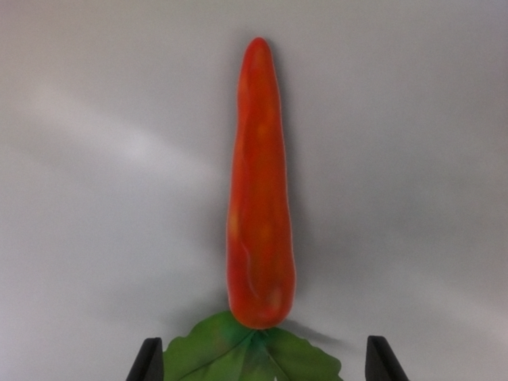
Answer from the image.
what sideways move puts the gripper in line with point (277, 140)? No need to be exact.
1 centimetre right, roughly.
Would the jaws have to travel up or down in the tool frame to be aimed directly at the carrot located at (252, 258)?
Move up.
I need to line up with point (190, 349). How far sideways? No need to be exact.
My estimate is 4 centimetres left.
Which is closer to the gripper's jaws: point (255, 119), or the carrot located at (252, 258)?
The carrot is closer.
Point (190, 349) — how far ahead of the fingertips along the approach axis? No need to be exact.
Point (190, 349) is 5 centimetres ahead.
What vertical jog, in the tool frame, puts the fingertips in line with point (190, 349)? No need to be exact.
It's 4 centimetres down.
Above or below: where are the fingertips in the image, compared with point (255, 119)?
In the image, the fingertips are below point (255, 119).
